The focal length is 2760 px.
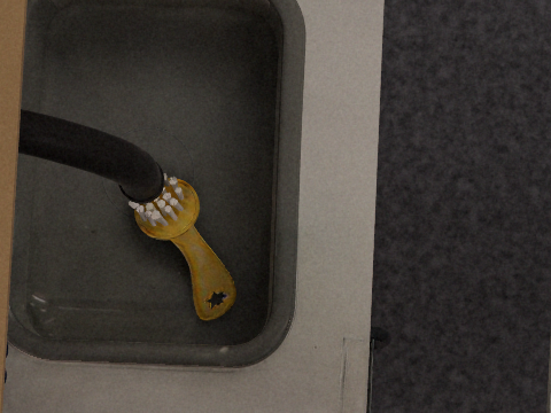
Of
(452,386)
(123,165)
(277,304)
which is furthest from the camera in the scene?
(452,386)

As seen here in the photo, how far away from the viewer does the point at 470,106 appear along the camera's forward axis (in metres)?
2.312

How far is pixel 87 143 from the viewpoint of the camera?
1.482 metres

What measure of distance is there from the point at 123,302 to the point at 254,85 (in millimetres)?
159

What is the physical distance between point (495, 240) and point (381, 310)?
0.111 meters

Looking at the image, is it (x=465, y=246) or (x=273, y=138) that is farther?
(x=465, y=246)

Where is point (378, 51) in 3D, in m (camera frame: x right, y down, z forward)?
(0.062, -0.094, 1.670)

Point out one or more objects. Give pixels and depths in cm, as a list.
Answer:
- yellow brush (178, 220): 170.7 cm

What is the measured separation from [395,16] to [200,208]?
2.085 feet

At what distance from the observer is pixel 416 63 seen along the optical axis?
231.7cm

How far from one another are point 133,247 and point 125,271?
1.6 centimetres

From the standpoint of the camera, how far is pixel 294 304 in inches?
64.96

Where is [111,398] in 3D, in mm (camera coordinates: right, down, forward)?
(-98, 115, 1647)

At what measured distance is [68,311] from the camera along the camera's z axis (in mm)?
1719

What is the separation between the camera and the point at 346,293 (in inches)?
65.08

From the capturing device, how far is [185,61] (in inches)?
68.39

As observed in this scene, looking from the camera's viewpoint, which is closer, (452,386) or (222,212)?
(222,212)

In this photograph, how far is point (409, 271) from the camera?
229.6cm
